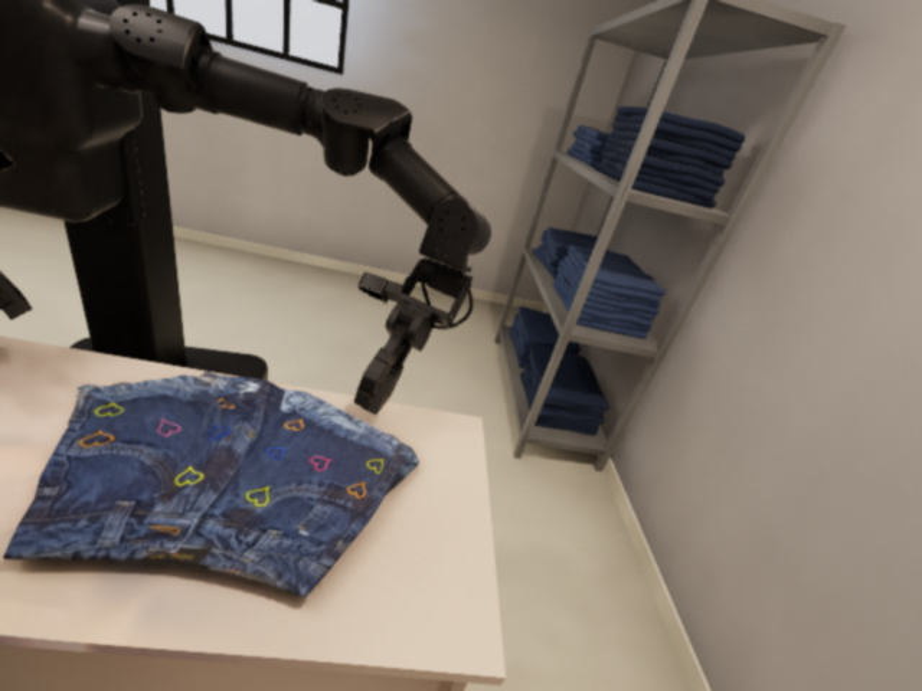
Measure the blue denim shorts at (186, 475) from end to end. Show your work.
True size ≈ 40.3 cm
Opposite edges: (49, 458), (382, 500)
Apparent size = √((382 − 49)² + (500 − 458)²) = 336 px
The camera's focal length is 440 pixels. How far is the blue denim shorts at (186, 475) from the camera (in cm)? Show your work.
Depth = focal length × true size / apparent size = 440 × 40.3 / 336 = 52.8 cm
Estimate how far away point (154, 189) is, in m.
1.032
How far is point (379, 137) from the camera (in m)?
0.693
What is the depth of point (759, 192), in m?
1.325
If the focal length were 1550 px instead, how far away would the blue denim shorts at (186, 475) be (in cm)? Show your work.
Depth = focal length × true size / apparent size = 1550 × 40.3 / 336 = 185.9 cm
